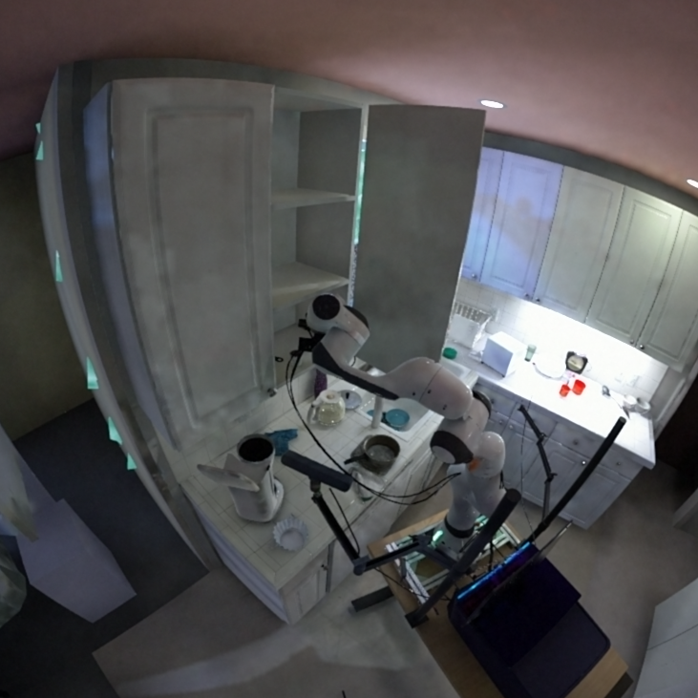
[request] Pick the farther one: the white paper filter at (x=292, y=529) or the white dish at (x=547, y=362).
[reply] The white dish, by depth.
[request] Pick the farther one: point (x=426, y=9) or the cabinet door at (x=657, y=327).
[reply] The cabinet door at (x=657, y=327), by depth.
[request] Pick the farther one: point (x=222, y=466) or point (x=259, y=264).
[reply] Point (x=222, y=466), by depth.
